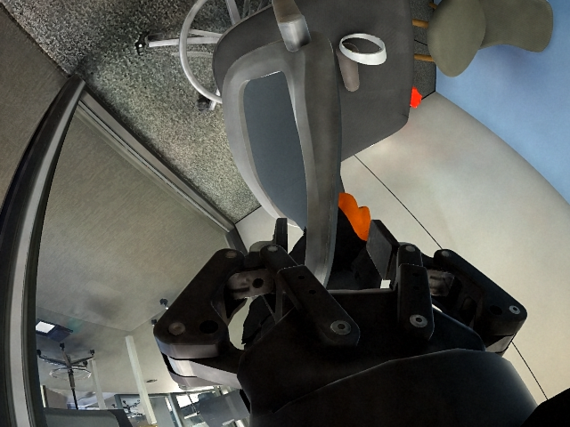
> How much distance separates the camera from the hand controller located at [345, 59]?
approx. 0.464 m
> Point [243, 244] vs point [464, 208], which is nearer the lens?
point [464, 208]
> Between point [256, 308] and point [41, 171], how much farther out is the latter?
approx. 0.120 m
